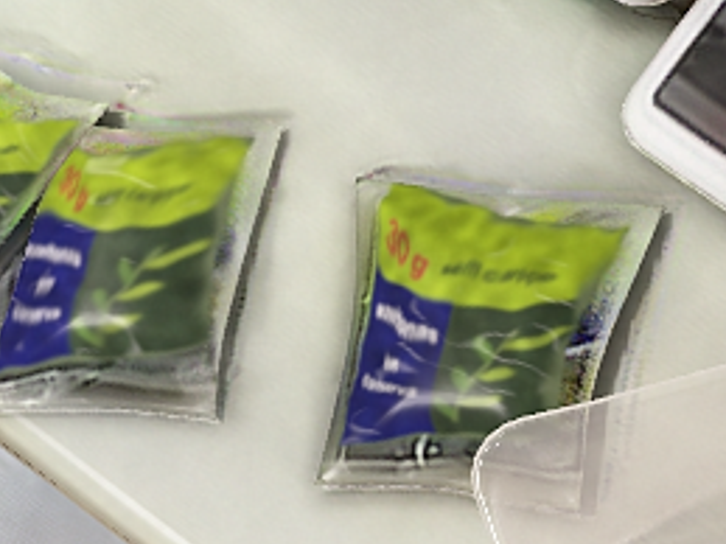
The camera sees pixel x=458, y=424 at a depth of 1.4 meters.
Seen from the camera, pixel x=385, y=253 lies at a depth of 1.5 meters.
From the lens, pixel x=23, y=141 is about 1.5 meters away.
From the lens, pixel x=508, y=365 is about 1.4 meters away.
